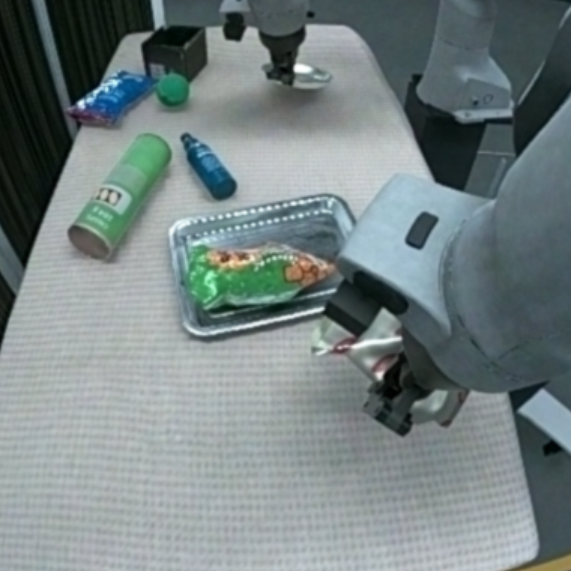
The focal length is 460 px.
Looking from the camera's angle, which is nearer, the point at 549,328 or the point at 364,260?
the point at 549,328

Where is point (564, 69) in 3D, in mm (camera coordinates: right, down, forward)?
(107, -76, 139)

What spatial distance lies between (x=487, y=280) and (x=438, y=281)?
3.8 cm

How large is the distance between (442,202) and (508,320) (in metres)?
0.082

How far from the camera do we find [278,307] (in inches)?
22.52

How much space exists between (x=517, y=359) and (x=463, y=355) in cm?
3.0

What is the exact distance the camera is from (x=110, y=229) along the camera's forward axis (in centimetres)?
57.5

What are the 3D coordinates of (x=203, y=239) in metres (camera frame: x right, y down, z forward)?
(-0.113, -0.063, 0.633)

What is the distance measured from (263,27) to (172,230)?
0.318 metres

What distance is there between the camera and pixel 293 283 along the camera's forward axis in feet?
1.737

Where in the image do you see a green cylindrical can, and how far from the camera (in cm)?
[145,155], 64.5 cm

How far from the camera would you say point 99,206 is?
576 millimetres

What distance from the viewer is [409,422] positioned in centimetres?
28.3

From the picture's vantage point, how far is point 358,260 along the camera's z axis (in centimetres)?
21.5

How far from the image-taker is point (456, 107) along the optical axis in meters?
0.815

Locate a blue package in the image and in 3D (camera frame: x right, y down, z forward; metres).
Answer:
[110, 99], at (-0.329, -0.344, 0.777)

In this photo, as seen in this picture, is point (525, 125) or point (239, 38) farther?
point (239, 38)

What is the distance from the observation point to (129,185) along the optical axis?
612 millimetres

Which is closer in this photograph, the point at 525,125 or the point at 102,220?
the point at 525,125

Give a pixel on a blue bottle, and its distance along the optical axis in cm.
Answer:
(215, 184), 64.8 cm
